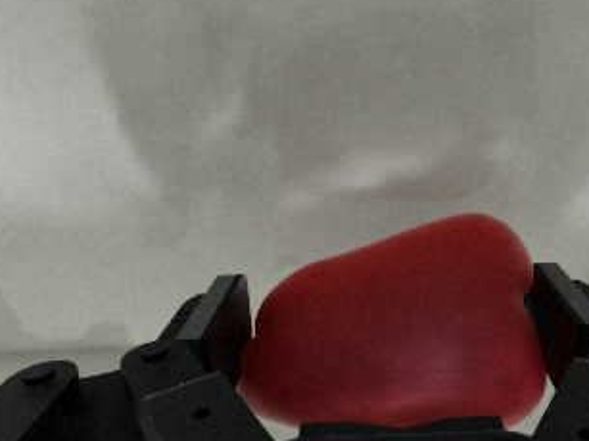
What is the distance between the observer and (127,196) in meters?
0.16

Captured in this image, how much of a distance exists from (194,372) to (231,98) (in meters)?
0.06

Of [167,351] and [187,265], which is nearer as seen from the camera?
[167,351]

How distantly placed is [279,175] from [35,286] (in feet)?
0.39

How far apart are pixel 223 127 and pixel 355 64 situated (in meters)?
0.04

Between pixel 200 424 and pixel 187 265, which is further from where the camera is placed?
pixel 187 265

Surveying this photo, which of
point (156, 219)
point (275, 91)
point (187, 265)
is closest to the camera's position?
point (275, 91)

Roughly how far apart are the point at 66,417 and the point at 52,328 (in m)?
0.17

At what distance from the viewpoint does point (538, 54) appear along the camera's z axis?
4.31 inches

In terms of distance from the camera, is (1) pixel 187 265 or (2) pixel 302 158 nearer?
(2) pixel 302 158

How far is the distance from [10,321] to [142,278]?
0.08m

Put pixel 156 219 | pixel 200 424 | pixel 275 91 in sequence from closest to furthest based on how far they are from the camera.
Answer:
pixel 200 424 → pixel 275 91 → pixel 156 219

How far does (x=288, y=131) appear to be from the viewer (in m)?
0.14

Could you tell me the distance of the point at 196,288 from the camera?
0.22 m

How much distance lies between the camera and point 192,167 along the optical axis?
0.15 meters

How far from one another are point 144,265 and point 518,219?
0.423 feet

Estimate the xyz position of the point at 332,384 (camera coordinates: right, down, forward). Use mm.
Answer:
(9, 36, 121)

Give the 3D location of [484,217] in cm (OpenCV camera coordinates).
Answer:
(4.8, -0.1, 13.2)

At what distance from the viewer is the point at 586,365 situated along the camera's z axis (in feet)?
0.27

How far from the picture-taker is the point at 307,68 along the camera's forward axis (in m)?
0.12

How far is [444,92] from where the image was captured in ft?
0.40

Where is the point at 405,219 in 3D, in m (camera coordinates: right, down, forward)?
(0.035, 0.000, 0.170)

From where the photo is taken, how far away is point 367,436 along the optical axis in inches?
3.19
